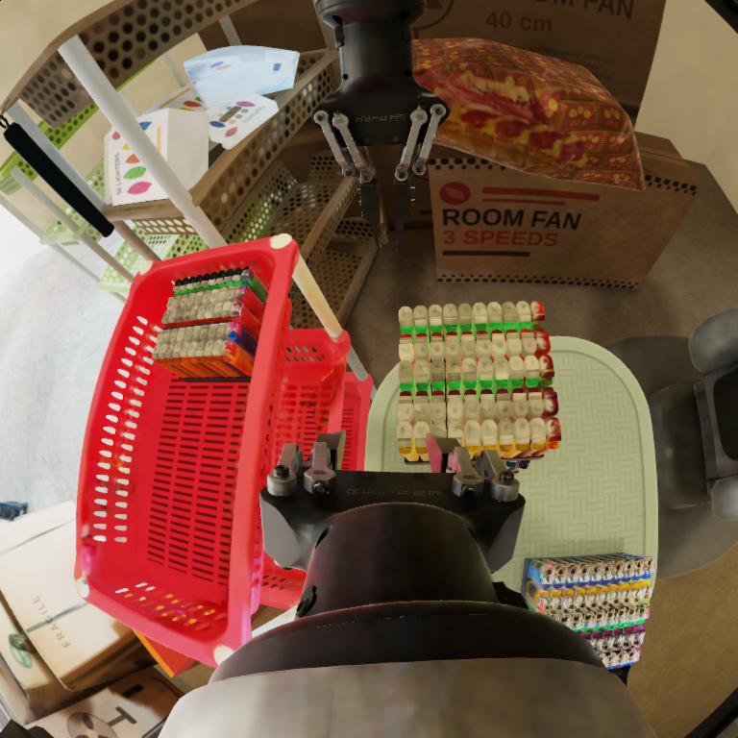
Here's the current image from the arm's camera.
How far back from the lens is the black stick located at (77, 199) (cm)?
36.1 cm
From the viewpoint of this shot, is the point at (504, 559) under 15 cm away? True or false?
True
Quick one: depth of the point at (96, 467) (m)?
0.369 m
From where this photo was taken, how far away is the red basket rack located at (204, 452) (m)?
0.421 m
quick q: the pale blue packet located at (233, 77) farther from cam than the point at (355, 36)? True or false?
True
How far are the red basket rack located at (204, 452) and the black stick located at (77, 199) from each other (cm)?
41.9 cm
